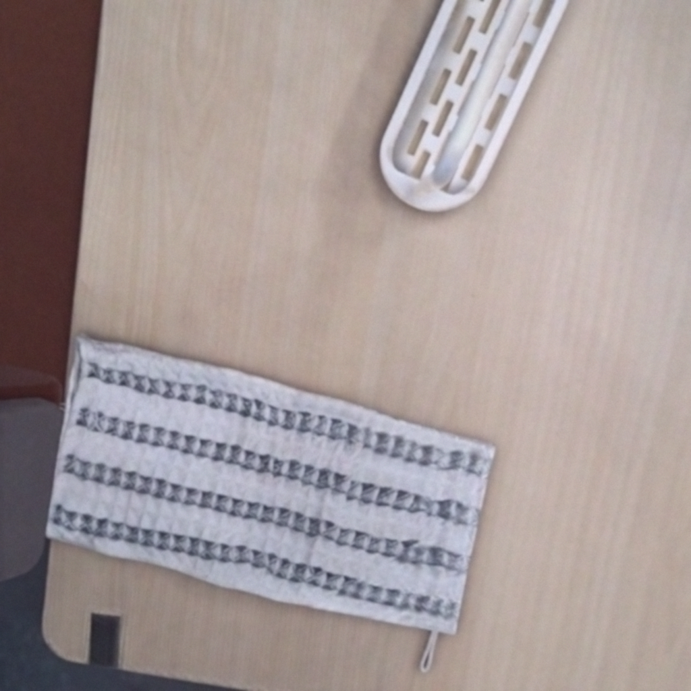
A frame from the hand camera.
[request] Work out how far the white dish towel at pixel x=223, y=434 is from the camera's viewpoint. Give it in centimetres.
[reply] 50.3 cm.
[request] If I'm looking through this camera, how far away is the small white towel rack at pixel x=428, y=130 (centimetres)?
[reply] 46.3 cm.
[request] Depth reading at point x=153, y=504 (centimetres)?
[reply] 51.2 cm.
